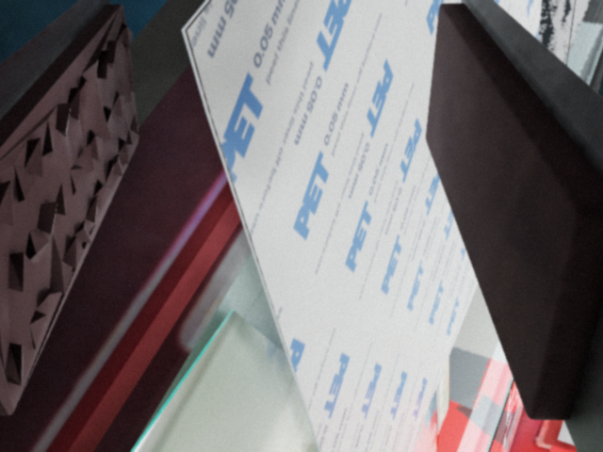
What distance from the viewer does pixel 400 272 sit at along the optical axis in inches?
6.79

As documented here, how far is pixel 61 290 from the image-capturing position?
66 mm

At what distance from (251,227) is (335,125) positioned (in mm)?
28

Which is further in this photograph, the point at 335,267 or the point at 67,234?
the point at 335,267

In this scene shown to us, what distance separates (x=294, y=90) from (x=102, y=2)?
0.028 m

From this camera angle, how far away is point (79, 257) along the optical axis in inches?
2.78

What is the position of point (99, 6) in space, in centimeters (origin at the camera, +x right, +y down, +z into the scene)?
(-2.5, -2.8, 8.9)

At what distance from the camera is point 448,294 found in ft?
0.740

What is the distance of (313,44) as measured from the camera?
101mm

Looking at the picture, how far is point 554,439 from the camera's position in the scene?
684 millimetres

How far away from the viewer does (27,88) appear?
0.212ft

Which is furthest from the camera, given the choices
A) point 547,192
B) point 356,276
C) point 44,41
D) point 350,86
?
point 356,276

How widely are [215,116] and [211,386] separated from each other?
0.041 meters

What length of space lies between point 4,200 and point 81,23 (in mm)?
36

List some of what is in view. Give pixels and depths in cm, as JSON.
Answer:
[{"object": "dark rectangular panel", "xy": [506, 416], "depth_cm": 56.5}]

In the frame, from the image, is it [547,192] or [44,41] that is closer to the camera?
[547,192]

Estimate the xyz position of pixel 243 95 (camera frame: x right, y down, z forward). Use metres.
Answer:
(-0.007, -0.016, 0.087)

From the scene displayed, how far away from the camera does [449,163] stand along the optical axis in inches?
3.37
